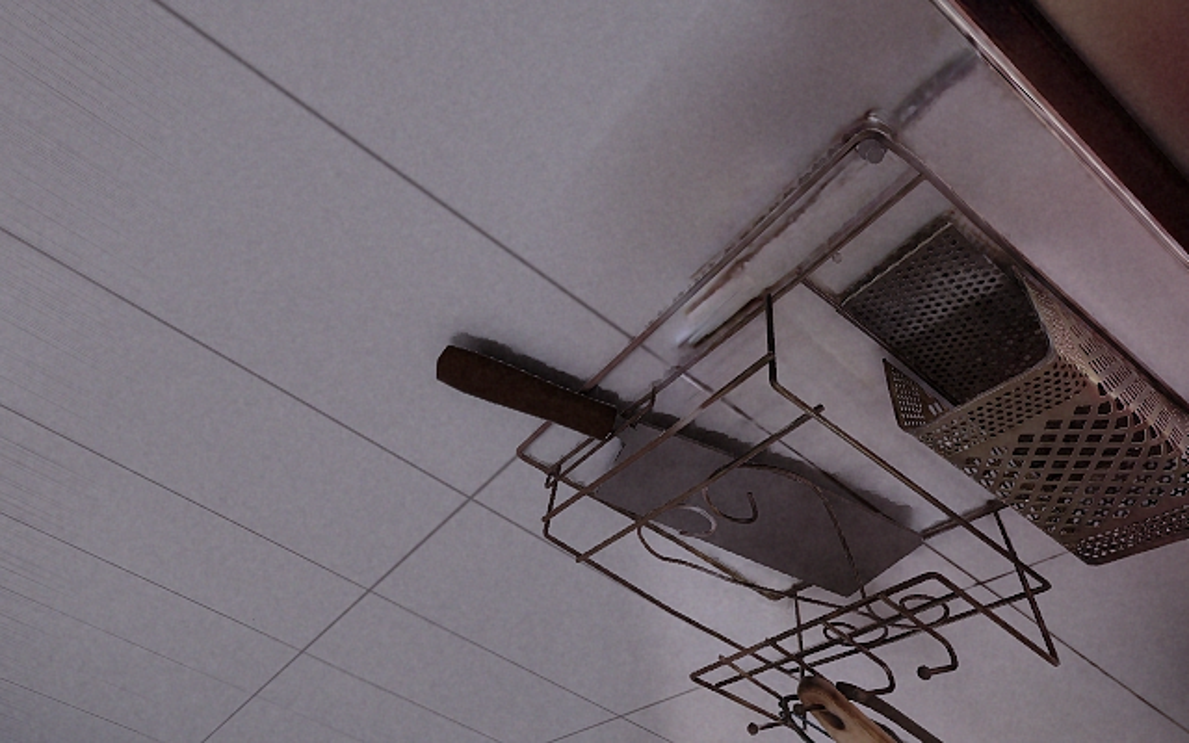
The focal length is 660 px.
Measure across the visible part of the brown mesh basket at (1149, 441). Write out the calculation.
Real size ≈ 18.7 cm
Edge pixels: (877, 276), (1181, 541)
Size in pixels = √((1181 - 877)² + (541 - 276)²) = 403 px
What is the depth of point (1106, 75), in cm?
42.9
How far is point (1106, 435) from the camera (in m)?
0.27
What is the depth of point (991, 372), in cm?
33.3
